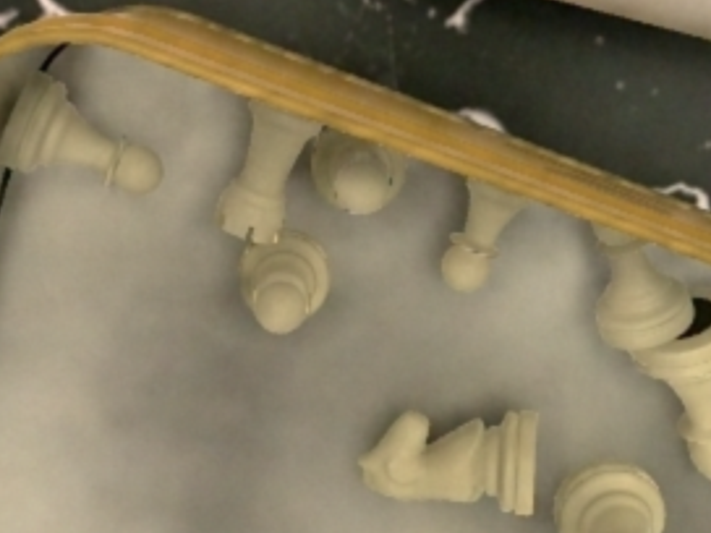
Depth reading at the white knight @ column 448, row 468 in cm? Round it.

20

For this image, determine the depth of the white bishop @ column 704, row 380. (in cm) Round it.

19

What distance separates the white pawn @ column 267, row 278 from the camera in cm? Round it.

18

